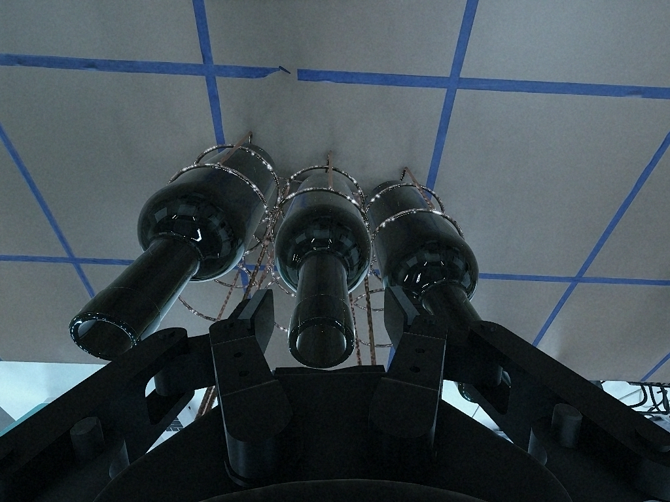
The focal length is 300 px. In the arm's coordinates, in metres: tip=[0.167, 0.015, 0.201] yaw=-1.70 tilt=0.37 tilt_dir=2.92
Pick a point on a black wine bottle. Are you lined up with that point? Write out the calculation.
Black wine bottle: pixel (317, 267)
Spot straight below the gripper: (333, 188)
Error right in the picture ≈ -0.007 m
Error up in the picture ≈ 0.008 m (measured in the arm's xy plane; from this camera angle, the point appears below the landing spot)
Picture right, in the arm's axes = (cos(yaw), sin(yaw)) = (cos(-1.70), sin(-1.70)) = (-0.129, -0.992)
Picture up, in the arm's axes = (-sin(yaw), cos(yaw)) = (0.992, -0.129)
Move = error right × picture right + error up × picture up = -0.007 × (-0.129, -0.992) + 0.008 × (0.992, -0.129) = (0.009, 0.006) m
New position = tip + move = (0.167, 0.015) + (0.009, 0.006) = (0.176, 0.021) m
Length of the move = √(0.009² + 0.006²) = 0.011 m
Lined up (within 0.02 m)? 0.011 < 0.02, so yes
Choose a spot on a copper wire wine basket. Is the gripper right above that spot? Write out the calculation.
Copper wire wine basket: pixel (278, 208)
Spot straight below the gripper: (333, 188)
Error right in the picture ≈ -0.044 m
Error up in the picture ≈ 0.000 m
Picture right, in the arm's axes = (cos(yaw), sin(yaw)) = (cos(-1.70), sin(-1.70)) = (-0.129, -0.992)
Picture up, in the arm's axes = (-sin(yaw), cos(yaw)) = (0.992, -0.129)
Move = error right × picture right + error up × picture up = -0.044 × (-0.129, -0.992) + 0.000 × (0.992, -0.129) = (0.006, 0.044) m
New position = tip + move = (0.167, 0.015) + (0.006, 0.044) = (0.173, 0.059) m
Length of the move = √(0.006² + 0.044²) = 0.044 m
Lined up (within 0.02 m)? 0.044 ≥ 0.02, so no
